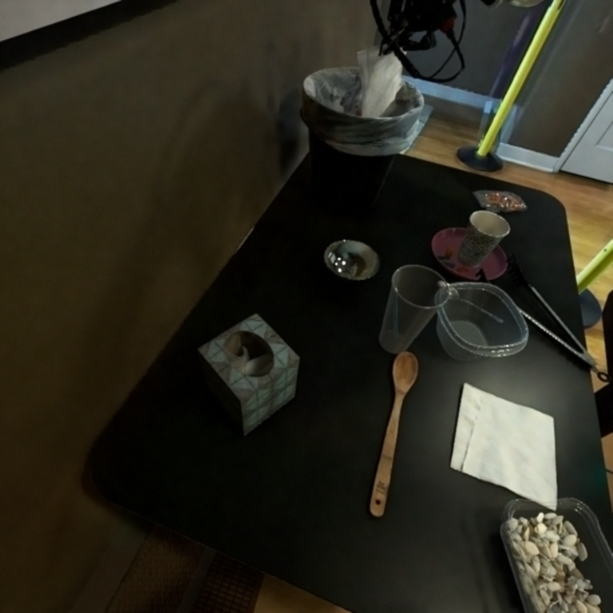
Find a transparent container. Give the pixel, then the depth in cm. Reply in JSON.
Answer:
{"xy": [484, 307], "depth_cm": 79.1}

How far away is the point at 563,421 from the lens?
2.261 feet

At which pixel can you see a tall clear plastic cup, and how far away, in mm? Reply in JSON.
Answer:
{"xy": [397, 329], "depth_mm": 674}

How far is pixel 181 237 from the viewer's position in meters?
0.66

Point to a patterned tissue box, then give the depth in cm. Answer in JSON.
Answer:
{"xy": [223, 354], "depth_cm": 56.0}

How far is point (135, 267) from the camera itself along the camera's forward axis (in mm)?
563

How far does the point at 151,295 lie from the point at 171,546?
25.41 inches

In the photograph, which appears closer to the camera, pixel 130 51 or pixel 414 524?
pixel 130 51

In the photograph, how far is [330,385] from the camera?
0.69 meters

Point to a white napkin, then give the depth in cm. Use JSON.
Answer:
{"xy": [522, 442], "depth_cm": 65.2}

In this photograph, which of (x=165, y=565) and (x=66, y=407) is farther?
(x=165, y=565)

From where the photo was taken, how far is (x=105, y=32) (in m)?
0.39

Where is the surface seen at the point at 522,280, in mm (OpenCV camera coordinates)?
(506, -61, 883)

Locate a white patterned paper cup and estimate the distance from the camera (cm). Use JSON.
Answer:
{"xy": [472, 250], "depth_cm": 87.7}

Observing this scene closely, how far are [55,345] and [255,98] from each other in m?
0.58

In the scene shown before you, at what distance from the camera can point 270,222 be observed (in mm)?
970

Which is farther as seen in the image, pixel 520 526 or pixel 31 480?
pixel 520 526

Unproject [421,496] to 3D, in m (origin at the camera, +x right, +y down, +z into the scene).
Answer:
(0.179, 0.296, 0.586)

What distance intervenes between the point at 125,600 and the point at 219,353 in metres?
0.62

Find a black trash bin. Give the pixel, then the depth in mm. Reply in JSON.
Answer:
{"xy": [354, 156], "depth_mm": 866}

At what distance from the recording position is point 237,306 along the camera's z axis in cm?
78.9

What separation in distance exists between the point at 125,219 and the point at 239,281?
1.129ft

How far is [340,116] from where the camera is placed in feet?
2.58
